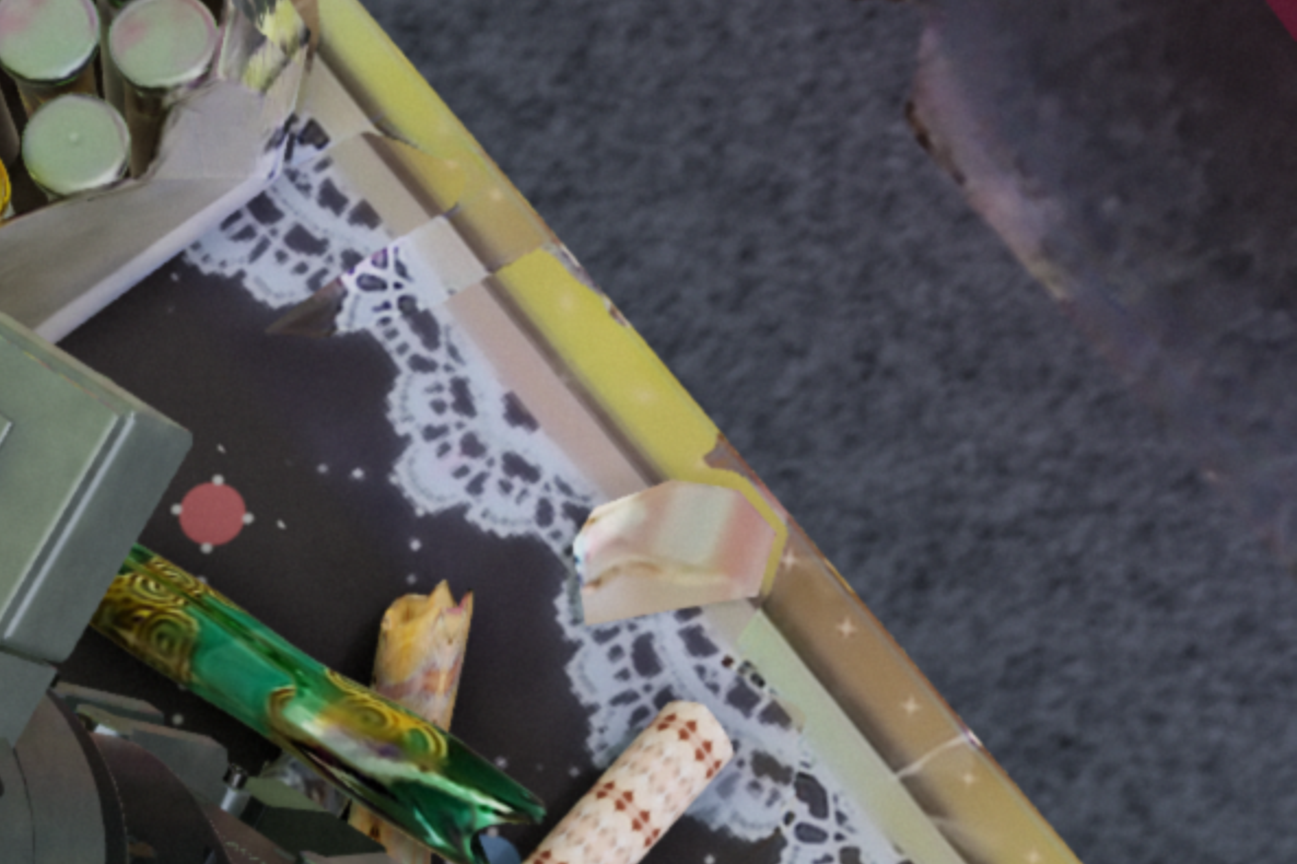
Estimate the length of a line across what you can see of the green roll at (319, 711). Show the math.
True size ≈ 1.9 cm
Endpoints: (291, 754), (343, 676)
Size in the image = √((343 − 291)² + (754 − 676)²) = 94 px
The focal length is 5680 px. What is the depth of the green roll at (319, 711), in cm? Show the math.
Distance from the camera = focal length × true size / size in the image = 5680 × 1.9 / 94 = 114.8 cm
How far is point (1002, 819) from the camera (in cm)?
116.1
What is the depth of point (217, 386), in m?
1.204
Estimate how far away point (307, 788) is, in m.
1.157
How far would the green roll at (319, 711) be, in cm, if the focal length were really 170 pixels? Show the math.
Distance from the camera = focal length × true size / size in the image = 170 × 1.9 / 94 = 3.4 cm
